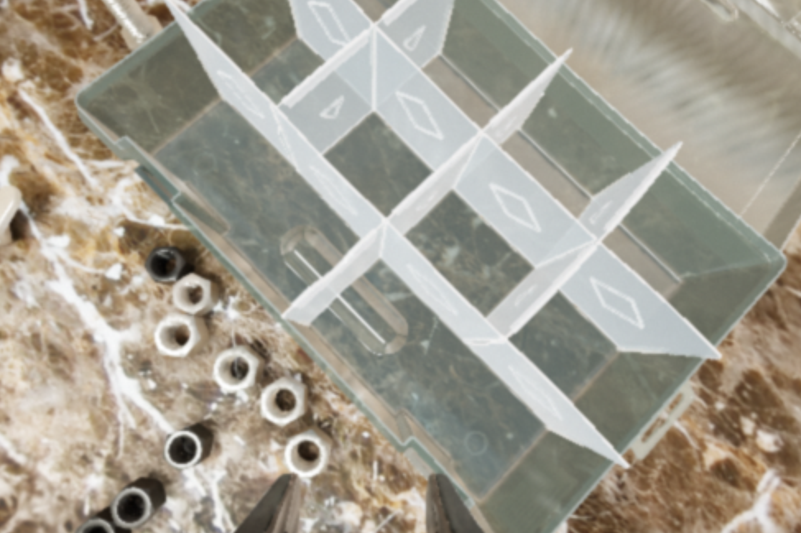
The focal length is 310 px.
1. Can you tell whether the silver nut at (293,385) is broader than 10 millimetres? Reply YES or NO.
YES
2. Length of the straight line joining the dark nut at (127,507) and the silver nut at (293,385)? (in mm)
110 millimetres
